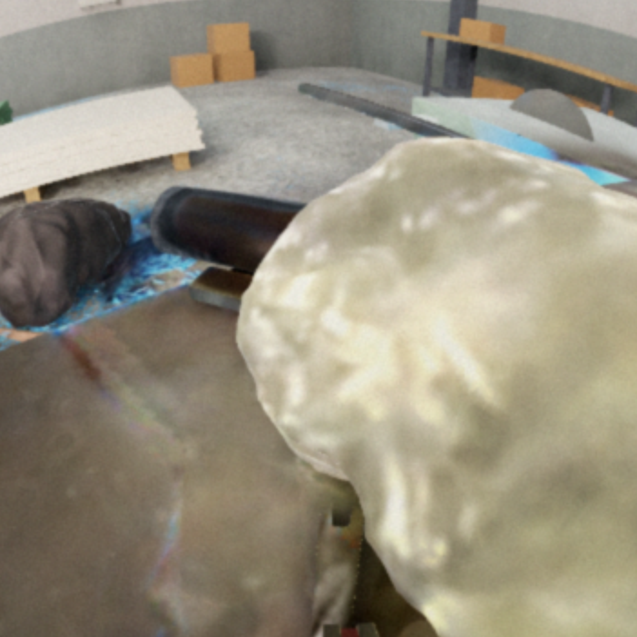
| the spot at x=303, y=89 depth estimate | 1157 millimeters |
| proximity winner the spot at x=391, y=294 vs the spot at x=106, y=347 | the spot at x=391, y=294 |
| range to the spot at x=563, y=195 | 83 millimeters |
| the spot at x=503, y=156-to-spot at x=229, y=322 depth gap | 149 millimeters |
